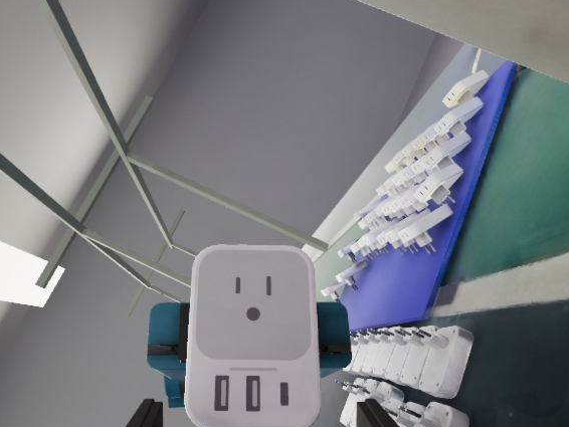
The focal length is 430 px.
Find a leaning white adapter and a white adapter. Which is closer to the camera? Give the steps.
Leaning white adapter: pixel (451, 119), depth: about 81.0 cm
White adapter: pixel (244, 368), depth: about 19.0 cm
Comparison: 19.0 < 81.0
Answer: white adapter
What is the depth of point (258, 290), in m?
0.203
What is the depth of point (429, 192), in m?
0.746
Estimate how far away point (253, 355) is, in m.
0.192
